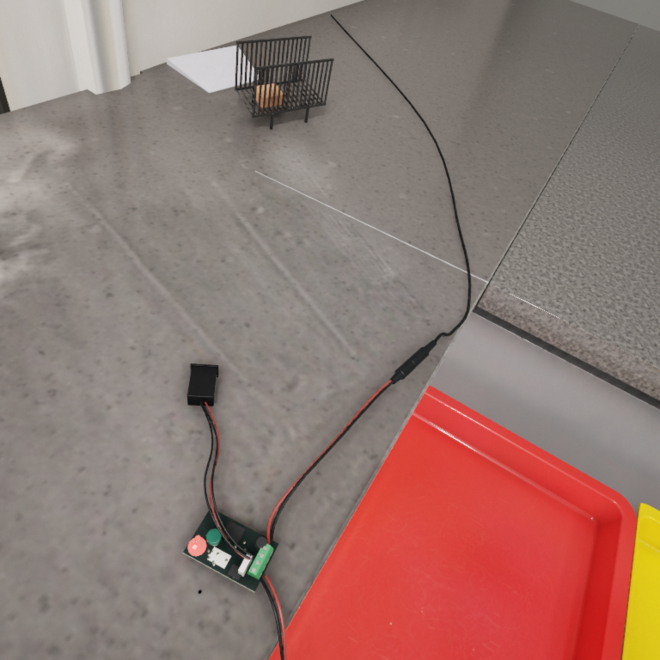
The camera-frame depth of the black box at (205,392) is 365mm.
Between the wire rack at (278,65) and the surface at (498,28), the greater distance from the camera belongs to the surface at (498,28).
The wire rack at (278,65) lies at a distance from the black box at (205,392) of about 448mm.
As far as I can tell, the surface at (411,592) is 397mm from the camera.
